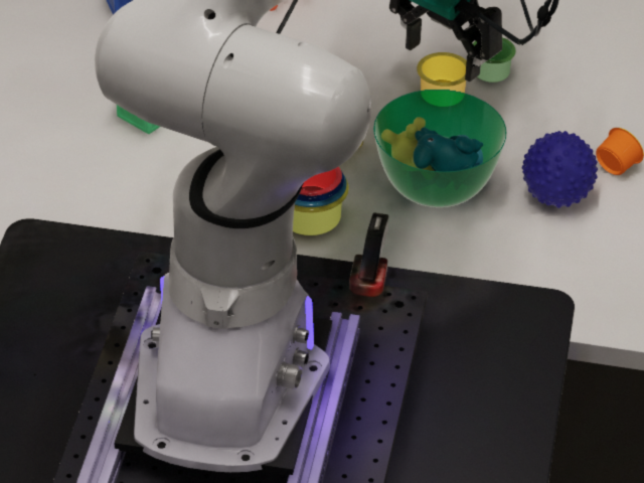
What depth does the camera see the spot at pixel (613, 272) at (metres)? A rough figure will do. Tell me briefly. About 2.5 m.
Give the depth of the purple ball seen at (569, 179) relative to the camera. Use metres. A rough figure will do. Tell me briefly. Roughly 2.5 m.
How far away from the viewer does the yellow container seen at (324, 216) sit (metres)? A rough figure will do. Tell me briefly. 2.5 m, roughly.
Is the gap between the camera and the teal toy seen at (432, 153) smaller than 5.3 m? yes
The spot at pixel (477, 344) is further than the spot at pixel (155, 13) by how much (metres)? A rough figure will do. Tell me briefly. Looks like 0.3 m.
